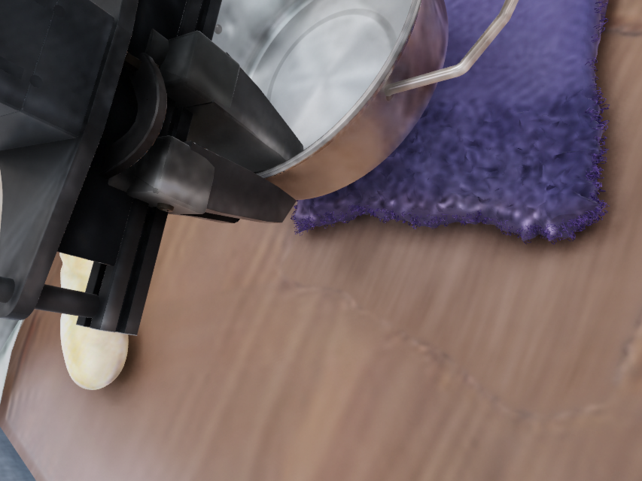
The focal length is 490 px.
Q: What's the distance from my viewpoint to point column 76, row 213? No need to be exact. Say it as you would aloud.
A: Ten centimetres.
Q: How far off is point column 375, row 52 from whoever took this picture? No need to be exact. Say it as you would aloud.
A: Seventeen centimetres.
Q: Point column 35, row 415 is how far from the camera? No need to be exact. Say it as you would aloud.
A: Twenty-six centimetres.
